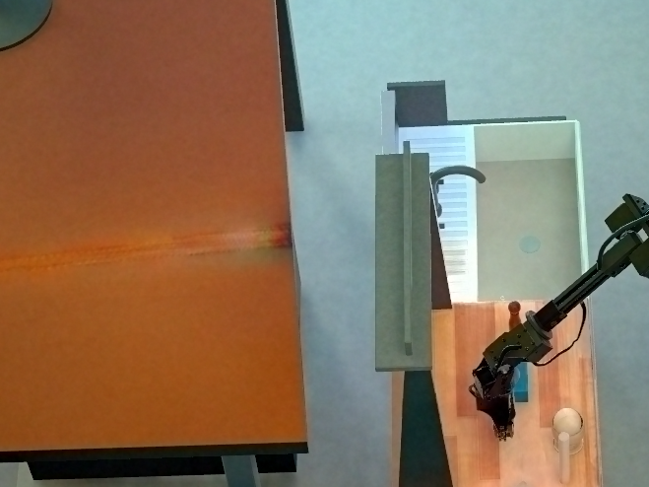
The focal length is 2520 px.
<question>Between pixel (298, 112) and the white cylindrical rod seen at (565, 463), which is at greater depth?</question>
<answer>pixel (298, 112)</answer>
<question>Between the wooden egg seen at (568, 416) and pixel (287, 82), which is at greater depth?</question>
<answer>pixel (287, 82)</answer>
<question>Between pixel (625, 249) and pixel (593, 66), which is at greater depth?</question>
<answer>pixel (593, 66)</answer>
<question>Need depth of pixel (543, 460) from the camera. [feet] Just the number.</question>
<answer>11.8</answer>
<question>If I drew a straight line from the wooden egg seen at (568, 416) to pixel (543, 460), how long would it be, in feet? Just the number.</question>
<answer>0.3</answer>
